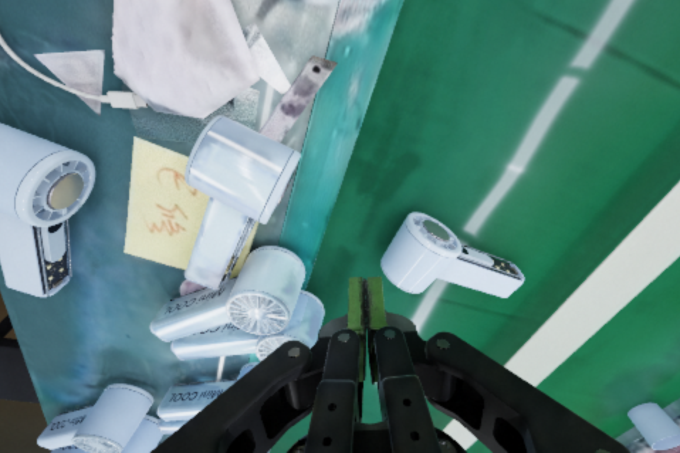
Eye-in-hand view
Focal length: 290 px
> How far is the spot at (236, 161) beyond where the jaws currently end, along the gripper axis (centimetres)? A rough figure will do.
6 cm
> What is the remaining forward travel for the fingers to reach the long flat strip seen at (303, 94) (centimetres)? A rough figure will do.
11 cm
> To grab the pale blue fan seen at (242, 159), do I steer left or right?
Left
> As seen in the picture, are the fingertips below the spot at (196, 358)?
No
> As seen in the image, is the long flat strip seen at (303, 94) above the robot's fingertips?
Yes
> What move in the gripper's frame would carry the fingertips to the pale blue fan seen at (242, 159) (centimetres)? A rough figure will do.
Left by 8 cm, up by 6 cm, forward by 6 cm
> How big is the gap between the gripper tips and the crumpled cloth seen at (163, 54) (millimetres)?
197 mm
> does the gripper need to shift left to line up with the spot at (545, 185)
No
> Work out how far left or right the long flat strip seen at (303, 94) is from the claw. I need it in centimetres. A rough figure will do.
Left by 4 cm
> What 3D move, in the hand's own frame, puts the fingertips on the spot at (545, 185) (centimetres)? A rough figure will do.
Right by 18 cm, up by 2 cm, forward by 15 cm
